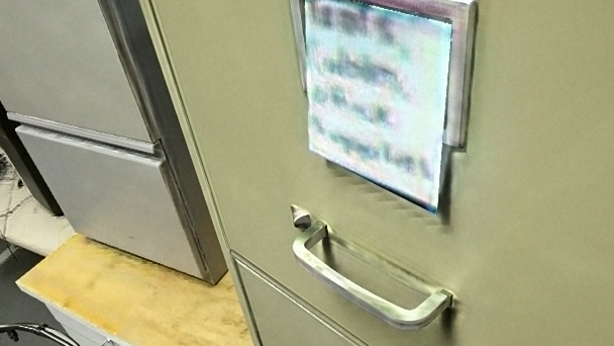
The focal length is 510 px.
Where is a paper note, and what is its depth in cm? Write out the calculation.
Location: (374, 126)
Opposite edges: (365, 179), (378, 7)
Size in pixels = sqrt((378 - 365)^2 + (179 - 7)^2) = 172 px
Real size ≈ 7.4 cm
Depth = focal length * real size / size in pixels = 510 * 7.4 / 172 = 21.9 cm
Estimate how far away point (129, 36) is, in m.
0.714
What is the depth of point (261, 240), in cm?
39.0
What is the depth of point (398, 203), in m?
0.245
